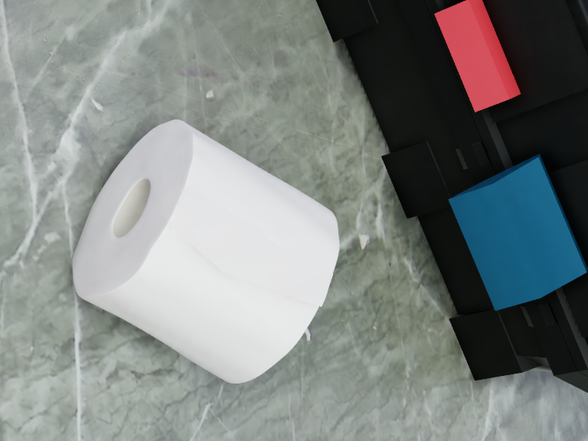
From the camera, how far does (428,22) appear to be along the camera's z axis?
120.7 centimetres

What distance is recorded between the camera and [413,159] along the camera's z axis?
4.203 ft

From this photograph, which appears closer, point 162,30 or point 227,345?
point 227,345

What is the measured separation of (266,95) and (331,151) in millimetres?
55

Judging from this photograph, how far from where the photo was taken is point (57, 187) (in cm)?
117.5

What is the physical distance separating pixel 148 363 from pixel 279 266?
0.116 metres

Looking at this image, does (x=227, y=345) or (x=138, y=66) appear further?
(x=138, y=66)

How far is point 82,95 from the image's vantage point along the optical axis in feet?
3.919

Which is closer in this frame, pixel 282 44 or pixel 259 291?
pixel 259 291

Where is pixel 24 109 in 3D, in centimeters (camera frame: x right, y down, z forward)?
(-15.0, -6.2, 117.2)

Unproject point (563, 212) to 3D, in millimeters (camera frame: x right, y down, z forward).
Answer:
(151, -5, 1184)

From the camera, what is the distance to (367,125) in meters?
1.305

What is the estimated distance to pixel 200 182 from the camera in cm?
110.0

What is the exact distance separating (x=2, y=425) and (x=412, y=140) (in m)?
0.315

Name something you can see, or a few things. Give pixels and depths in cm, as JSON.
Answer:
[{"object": "white paper towel roll", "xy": [180, 217], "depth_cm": 108.8}]

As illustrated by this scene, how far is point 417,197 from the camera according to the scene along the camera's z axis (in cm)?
129.2

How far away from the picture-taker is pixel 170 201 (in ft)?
3.600

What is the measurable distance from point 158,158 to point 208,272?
7.6 cm
